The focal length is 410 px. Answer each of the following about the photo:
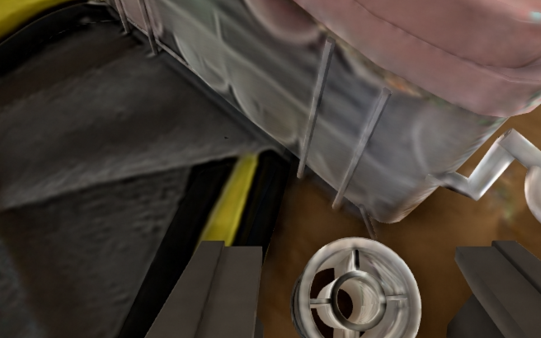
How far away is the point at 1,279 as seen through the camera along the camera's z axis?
0.111 metres

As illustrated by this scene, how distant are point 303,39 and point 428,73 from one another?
2.9cm

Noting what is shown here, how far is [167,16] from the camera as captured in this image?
0.373 ft

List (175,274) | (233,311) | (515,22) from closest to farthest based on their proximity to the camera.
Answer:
(515,22), (233,311), (175,274)

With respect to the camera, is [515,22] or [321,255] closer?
[515,22]

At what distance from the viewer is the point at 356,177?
10.0 centimetres

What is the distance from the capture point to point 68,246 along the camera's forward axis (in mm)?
113

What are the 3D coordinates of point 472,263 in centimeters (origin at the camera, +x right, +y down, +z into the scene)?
(3.7, 1.7, 7.5)

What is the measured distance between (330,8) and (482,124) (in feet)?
0.097

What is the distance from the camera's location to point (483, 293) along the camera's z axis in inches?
2.76

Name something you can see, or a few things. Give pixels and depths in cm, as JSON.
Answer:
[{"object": "thread spool", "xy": [357, 271], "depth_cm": 8.4}]

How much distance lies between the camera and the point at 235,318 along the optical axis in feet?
0.205

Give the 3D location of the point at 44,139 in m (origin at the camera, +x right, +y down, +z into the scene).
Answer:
(-0.065, -0.009, 0.121)

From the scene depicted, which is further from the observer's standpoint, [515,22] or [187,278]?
[187,278]

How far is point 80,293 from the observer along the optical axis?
0.358 ft

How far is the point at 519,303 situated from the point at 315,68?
53mm

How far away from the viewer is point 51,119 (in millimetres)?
123

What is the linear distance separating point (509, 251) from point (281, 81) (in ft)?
0.189
